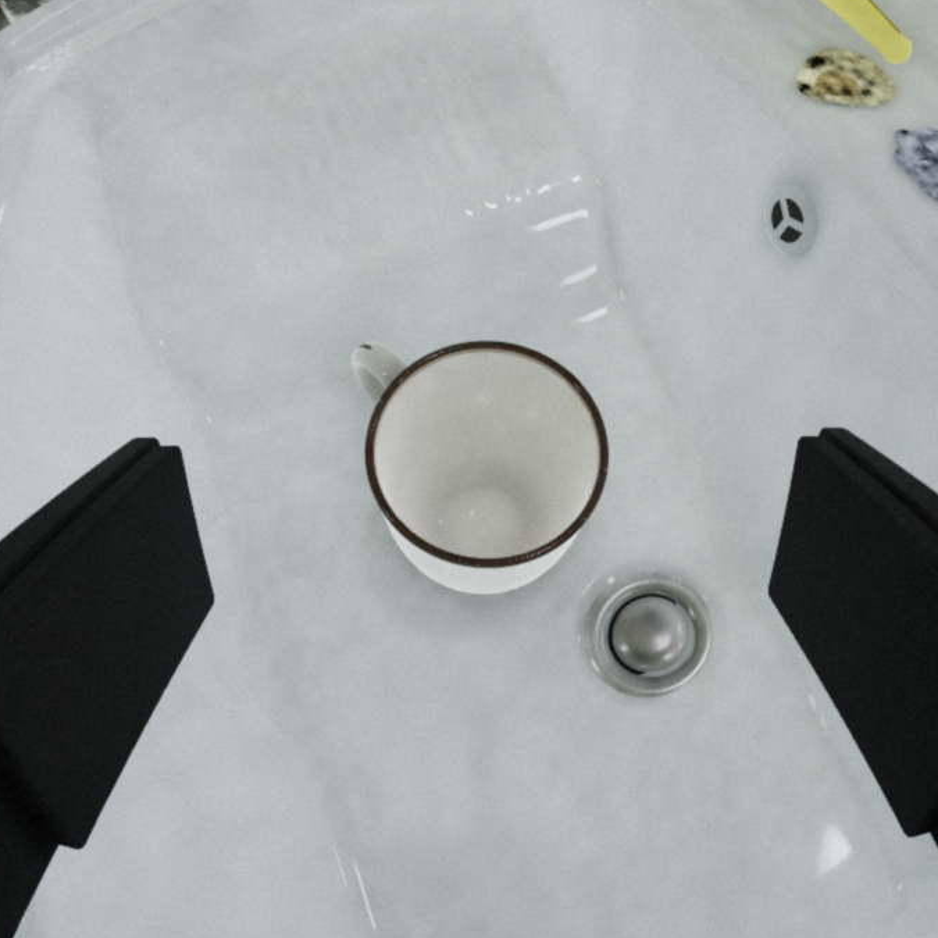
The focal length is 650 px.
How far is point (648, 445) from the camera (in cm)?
30.2
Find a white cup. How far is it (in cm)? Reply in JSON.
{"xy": [449, 469], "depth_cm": 28.7}
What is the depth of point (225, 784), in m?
0.211
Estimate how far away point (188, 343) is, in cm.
30.3
